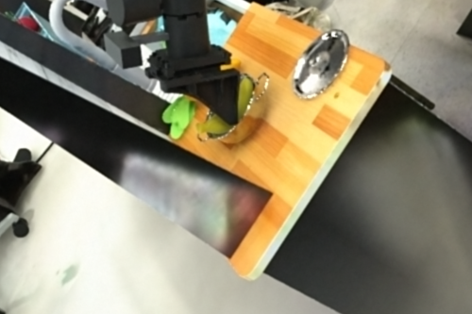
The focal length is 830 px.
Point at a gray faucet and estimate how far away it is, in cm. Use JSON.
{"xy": [92, 52], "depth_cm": 138.1}
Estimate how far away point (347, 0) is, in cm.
218.6
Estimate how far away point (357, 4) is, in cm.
214.0
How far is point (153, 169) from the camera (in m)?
0.913
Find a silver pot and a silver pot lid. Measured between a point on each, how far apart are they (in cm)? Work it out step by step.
Silver pot: pixel (239, 130), depth ≈ 106.9 cm
Silver pot lid: pixel (325, 48), depth ≈ 104.1 cm
Difference in the image plane ≈ 15.0 cm
Depth difference = 106.9 − 104.1 = 2.8 cm
Distance = √(difference in the image plane² + depth difference²) = √(15.0² + 2.8²) = 15.3 cm
